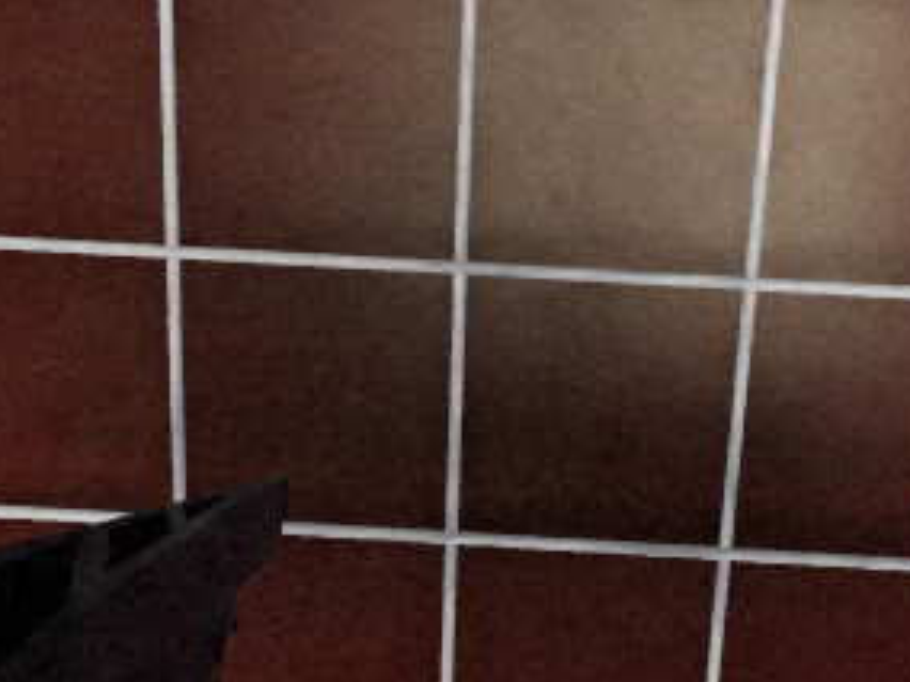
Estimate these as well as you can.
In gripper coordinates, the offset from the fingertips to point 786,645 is 0.04 metres right, 0.06 metres down and 0.07 metres forward.
